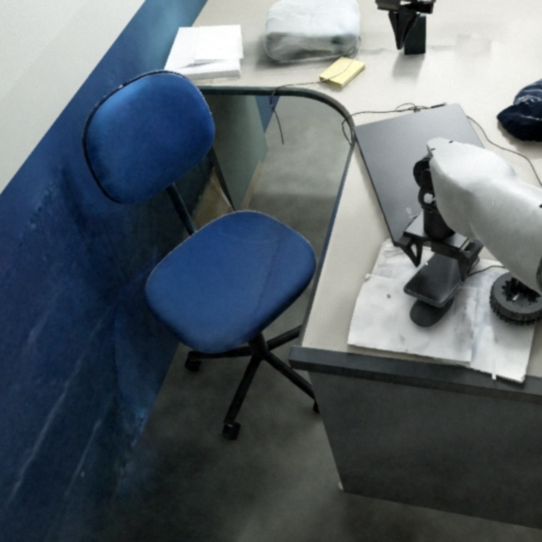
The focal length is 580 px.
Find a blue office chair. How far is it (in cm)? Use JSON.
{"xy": [137, 151], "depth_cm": 138.1}
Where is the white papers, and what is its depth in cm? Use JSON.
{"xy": [193, 69], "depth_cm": 162.7}
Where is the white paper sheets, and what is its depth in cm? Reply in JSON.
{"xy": [389, 326], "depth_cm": 102.7}
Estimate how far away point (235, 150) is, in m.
2.189
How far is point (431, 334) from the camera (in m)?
1.004
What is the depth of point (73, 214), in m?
1.384
